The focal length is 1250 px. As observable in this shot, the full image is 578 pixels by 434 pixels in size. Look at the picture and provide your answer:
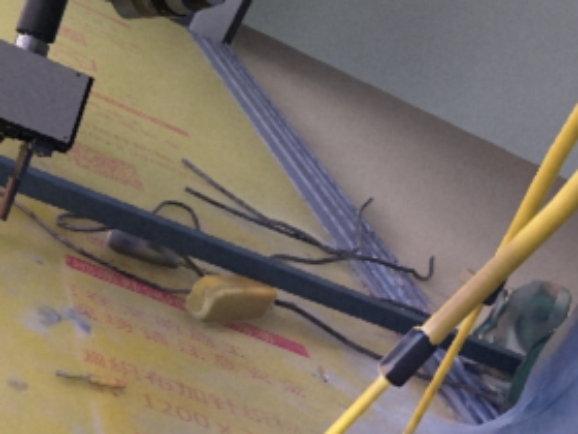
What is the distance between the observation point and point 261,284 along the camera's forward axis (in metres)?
1.71

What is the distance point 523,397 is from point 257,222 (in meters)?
0.67

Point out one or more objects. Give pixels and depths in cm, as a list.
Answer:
- dark grey metal bar [236, 263]: 167.9 cm

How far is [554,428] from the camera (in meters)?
1.62

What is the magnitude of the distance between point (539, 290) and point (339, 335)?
41.1 cm

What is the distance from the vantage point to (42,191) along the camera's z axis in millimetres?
1520

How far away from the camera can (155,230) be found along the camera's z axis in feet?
5.27

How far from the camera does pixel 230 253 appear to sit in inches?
65.65

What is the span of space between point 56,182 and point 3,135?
205mm

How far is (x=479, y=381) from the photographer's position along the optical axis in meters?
1.95

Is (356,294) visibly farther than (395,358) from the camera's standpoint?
Yes

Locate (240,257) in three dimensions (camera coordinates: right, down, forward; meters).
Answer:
(-0.065, 0.054, 1.677)

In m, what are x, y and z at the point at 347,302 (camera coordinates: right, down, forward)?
(0.084, 0.122, 1.783)

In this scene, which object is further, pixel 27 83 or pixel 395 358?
pixel 27 83

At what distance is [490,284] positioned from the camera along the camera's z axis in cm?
93.8

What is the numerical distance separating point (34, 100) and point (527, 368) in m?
0.95

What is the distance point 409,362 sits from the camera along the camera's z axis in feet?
3.09

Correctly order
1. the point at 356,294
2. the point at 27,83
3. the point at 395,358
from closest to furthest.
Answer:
1. the point at 395,358
2. the point at 27,83
3. the point at 356,294
